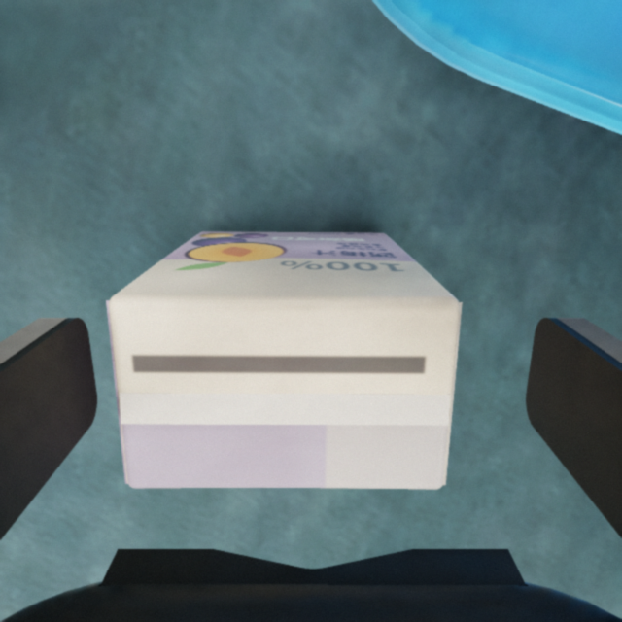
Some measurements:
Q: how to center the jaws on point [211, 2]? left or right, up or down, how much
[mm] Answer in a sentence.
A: Move the gripper 30 mm to the left and 82 mm up.
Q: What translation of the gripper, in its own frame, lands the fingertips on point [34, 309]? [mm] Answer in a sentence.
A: Move the gripper 97 mm to the left, 14 mm down and 74 mm forward.
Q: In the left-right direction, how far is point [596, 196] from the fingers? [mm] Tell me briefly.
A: Probably 96 mm to the right.
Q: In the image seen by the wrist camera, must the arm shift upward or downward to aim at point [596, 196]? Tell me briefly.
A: Shift up.
